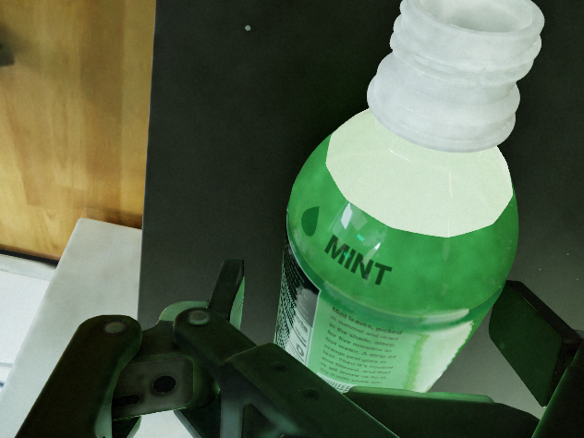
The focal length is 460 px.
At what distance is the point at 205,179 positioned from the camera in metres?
0.171

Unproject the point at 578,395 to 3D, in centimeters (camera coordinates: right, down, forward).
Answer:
(5.4, 3.3, 8.9)

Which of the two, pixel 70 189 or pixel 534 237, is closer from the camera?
pixel 534 237

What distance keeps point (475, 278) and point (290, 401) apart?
54 millimetres

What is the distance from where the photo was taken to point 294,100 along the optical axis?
0.470 ft

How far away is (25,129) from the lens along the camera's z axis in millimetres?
726

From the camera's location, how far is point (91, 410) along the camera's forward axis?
0.079 metres

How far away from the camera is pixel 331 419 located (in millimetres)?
76

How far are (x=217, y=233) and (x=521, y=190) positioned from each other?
0.119 m

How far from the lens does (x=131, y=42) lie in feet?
1.989

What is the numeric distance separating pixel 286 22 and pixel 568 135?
98 millimetres

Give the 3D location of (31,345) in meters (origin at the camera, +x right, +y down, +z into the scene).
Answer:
(-0.382, 0.185, 0.671)

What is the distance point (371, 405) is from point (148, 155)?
0.376 ft

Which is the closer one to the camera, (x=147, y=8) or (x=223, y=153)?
(x=223, y=153)

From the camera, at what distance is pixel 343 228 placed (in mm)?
108

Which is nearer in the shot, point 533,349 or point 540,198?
point 533,349

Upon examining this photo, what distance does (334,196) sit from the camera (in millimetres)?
110
